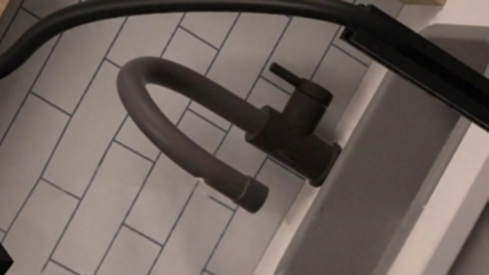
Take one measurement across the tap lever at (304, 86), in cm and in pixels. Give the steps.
Physical size ≈ 5.4 cm
Edge pixels: (269, 66), (331, 101)
Size in pixels = √((331 − 269)² + (101 − 66)²) = 71 px
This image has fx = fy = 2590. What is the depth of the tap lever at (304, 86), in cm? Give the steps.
Depth = focal length × physical size ÷ size in pixels = 2590 × 5.4 ÷ 71 = 197.0 cm
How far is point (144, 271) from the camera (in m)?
1.970
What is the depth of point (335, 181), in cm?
193.8
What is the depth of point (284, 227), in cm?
198.5
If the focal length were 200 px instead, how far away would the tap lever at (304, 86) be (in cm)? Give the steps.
Depth = focal length × physical size ÷ size in pixels = 200 × 5.4 ÷ 71 = 15.2 cm
